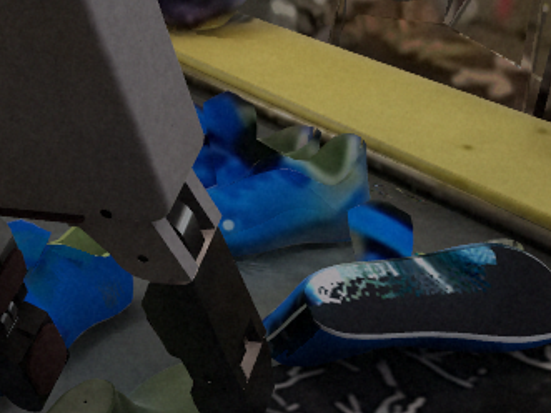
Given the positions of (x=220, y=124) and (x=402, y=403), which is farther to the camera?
(x=220, y=124)

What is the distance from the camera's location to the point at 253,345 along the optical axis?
0.526m

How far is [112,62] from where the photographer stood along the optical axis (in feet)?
1.215

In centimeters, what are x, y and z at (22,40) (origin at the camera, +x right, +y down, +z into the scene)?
(-8.5, -5.5, 37.5)

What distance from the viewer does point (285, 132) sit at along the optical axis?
1268mm

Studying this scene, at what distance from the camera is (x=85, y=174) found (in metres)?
0.419

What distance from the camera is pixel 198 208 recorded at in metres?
0.464

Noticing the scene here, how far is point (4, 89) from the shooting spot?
0.397 m

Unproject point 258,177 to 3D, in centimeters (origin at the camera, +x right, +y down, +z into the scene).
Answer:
(-1.6, -2.9, 111.5)

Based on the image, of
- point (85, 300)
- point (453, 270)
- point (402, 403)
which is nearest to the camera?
point (402, 403)

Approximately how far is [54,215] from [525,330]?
47.7 centimetres

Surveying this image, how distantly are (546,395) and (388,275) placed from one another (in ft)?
0.449

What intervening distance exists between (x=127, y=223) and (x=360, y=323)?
0.350 metres

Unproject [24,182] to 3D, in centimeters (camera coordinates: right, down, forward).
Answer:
(-9.7, -0.9, 43.5)

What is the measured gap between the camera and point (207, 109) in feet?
3.835

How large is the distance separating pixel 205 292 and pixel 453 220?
806mm

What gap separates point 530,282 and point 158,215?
1.614 ft

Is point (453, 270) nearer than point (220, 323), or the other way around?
point (220, 323)

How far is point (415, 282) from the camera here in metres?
0.804

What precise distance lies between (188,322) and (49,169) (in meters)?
0.095

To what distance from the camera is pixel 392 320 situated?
77.5 cm

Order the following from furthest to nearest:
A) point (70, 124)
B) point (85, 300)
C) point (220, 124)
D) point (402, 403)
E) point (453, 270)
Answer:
1. point (220, 124)
2. point (85, 300)
3. point (453, 270)
4. point (402, 403)
5. point (70, 124)

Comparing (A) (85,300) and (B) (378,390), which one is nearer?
(B) (378,390)
